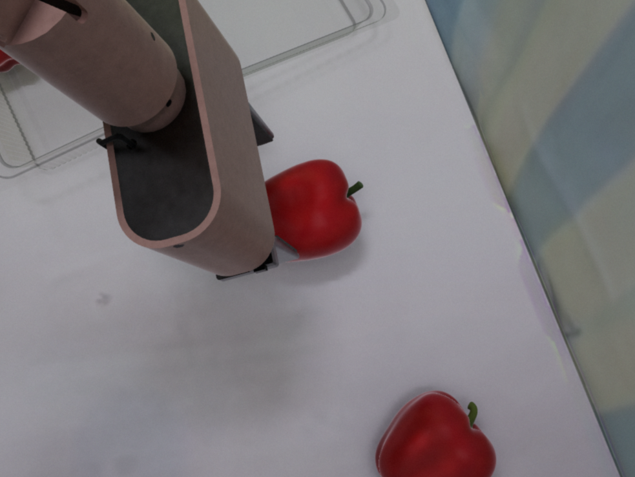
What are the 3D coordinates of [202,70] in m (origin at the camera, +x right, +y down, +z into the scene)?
(-0.056, -0.082, 0.378)

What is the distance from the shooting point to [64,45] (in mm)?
279

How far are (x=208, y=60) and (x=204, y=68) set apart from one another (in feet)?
0.044

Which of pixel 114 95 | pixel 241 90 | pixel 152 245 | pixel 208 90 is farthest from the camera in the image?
pixel 241 90

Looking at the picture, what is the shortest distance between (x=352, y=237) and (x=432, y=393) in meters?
0.132

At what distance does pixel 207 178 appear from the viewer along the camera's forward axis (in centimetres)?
35.8

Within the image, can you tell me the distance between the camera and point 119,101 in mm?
325

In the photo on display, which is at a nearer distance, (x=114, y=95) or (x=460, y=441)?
(x=114, y=95)

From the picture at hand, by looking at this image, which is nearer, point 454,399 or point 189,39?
point 189,39

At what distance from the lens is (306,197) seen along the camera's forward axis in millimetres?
581

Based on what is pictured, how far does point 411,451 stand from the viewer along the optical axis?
21.32 inches

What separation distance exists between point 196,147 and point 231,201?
30mm

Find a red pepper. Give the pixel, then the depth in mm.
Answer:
(433,432), 539 mm

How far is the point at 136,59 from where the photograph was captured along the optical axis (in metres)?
0.315

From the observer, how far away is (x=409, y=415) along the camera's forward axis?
0.556 meters

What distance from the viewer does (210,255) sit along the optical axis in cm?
38.8

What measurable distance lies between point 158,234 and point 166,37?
3.91 inches

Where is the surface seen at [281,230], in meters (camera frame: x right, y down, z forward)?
(-0.027, -0.006, 0.586)
